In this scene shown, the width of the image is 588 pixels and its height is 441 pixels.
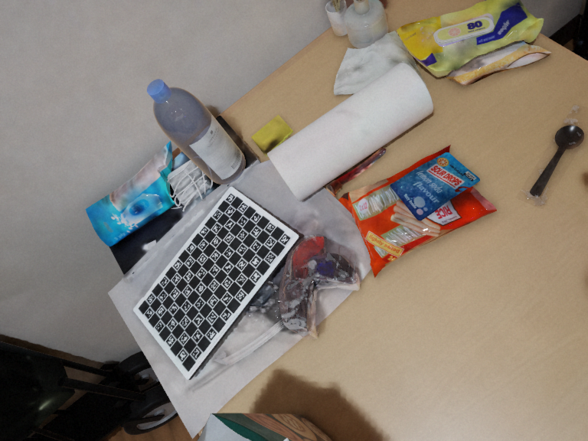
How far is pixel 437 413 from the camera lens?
2.085 feet

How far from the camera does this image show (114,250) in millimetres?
917

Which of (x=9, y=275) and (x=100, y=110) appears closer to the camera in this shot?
(x=100, y=110)

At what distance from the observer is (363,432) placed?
2.153 feet

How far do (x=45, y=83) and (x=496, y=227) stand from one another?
30.39 inches

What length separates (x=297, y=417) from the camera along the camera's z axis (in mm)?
655

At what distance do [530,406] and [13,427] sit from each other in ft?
3.85

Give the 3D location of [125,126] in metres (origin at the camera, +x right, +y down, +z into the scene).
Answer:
(-0.335, -0.186, 0.900)

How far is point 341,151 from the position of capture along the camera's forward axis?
76.2 cm

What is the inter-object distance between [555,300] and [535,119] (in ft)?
1.01

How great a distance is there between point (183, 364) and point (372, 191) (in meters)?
0.43

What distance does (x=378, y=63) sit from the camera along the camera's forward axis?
0.88 meters

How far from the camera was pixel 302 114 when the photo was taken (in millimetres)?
926

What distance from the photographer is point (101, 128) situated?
0.87 meters

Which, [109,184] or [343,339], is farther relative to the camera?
[109,184]

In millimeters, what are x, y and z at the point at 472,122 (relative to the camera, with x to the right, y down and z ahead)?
(312, -173, 796)

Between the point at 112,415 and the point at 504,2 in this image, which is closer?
the point at 504,2
